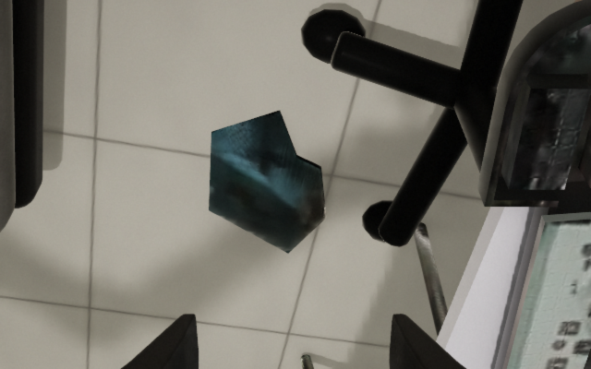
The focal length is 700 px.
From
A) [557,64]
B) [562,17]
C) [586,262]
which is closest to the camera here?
[562,17]

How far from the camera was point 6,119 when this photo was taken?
67.3cm

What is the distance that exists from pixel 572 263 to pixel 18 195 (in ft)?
2.122

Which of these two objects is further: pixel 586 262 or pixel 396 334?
pixel 586 262

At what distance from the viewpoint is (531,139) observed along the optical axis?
0.974ft

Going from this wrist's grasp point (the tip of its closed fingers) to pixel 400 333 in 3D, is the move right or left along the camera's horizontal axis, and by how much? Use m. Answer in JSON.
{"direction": "right", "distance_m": 0.022}

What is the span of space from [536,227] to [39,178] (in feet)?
2.095

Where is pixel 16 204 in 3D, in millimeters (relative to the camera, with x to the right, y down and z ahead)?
(-320, 23, 796)

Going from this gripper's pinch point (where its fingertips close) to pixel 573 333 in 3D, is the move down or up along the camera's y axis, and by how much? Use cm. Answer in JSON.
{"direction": "down", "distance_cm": 3.8}

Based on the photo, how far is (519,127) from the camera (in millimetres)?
297

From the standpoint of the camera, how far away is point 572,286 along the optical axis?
1.059 ft

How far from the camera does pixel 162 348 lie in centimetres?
13.4

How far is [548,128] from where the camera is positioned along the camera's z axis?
294mm

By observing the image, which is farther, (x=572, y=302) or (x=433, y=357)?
(x=572, y=302)

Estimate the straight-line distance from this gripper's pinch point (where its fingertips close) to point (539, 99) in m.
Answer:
0.175

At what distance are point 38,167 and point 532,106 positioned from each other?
646mm

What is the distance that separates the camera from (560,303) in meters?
0.329

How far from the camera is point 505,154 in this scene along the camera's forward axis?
1.038 feet

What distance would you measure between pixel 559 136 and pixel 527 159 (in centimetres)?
1.6

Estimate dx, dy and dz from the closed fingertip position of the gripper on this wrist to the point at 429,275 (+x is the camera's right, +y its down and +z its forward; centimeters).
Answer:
(17.0, 8.0, 71.6)

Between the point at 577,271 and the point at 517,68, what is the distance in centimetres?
10.3

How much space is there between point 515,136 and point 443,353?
19.2cm

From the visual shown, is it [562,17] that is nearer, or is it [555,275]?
[562,17]

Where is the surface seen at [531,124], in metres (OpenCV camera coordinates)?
(0.099, -0.025, 0.293)

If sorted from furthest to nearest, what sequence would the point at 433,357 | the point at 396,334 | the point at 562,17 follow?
the point at 562,17, the point at 396,334, the point at 433,357

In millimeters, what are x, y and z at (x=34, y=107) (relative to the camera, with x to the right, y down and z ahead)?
(-278, -82, 742)

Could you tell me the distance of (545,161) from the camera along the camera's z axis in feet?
0.995
